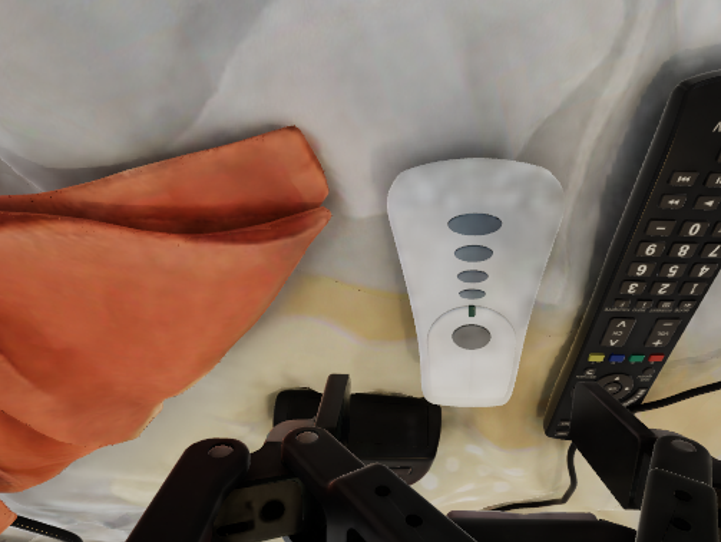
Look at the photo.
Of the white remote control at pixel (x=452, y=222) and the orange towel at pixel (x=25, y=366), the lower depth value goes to the white remote control.
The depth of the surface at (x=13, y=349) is 0.204 metres.
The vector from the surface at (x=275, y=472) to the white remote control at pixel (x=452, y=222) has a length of 0.094 metres.
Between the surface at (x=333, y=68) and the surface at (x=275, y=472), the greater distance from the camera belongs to the surface at (x=333, y=68).
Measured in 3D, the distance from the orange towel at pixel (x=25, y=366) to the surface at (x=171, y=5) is 0.157 metres.
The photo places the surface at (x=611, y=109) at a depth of 0.174 metres.
